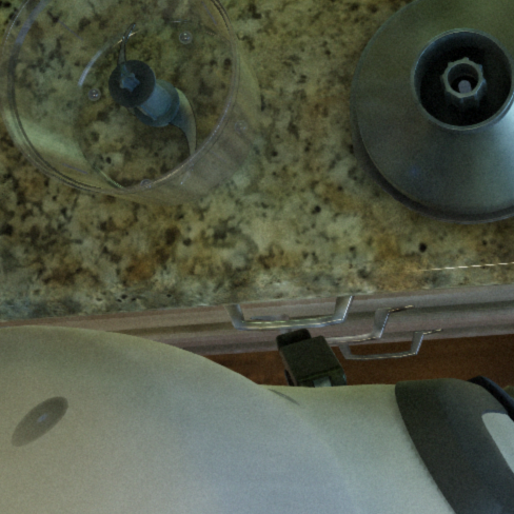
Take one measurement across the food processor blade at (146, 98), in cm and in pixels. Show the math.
Actual size ~ 3.1 cm
Opposite edges: (129, 111), (169, 83)
Apparent size = sqrt((169 - 129)**2 + (111 - 83)**2) = 49 px
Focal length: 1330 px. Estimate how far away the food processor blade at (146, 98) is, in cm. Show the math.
Distance = focal length * actual size / apparent size = 1330 * 3.1 / 49 = 84.1 cm
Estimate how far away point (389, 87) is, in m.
0.733
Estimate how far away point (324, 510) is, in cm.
30.0
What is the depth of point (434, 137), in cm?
71.3
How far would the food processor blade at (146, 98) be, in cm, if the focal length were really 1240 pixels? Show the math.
Distance = focal length * actual size / apparent size = 1240 * 3.1 / 49 = 78.4 cm
